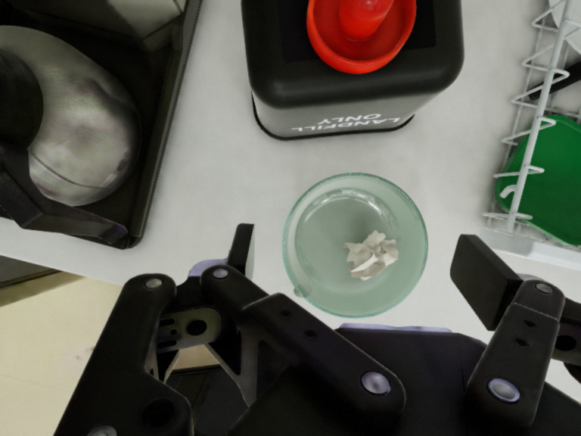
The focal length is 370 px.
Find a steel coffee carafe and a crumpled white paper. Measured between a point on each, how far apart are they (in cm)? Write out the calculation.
Steel coffee carafe: at (89, 129), depth ≈ 32.9 cm
Crumpled white paper: at (377, 258), depth ≈ 39.2 cm
Gap across the image ≈ 29.4 cm
Depth gap = 39.2 - 32.9 = 6.3 cm
Straight-line distance = √(gap across the image² + depth gap²) = √(29.4² + 6.3²) = 30.1 cm
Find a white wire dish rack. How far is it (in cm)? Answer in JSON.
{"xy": [551, 253], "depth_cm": 31.4}
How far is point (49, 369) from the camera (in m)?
1.320
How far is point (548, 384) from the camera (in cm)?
8.4
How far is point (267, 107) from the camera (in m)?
0.304
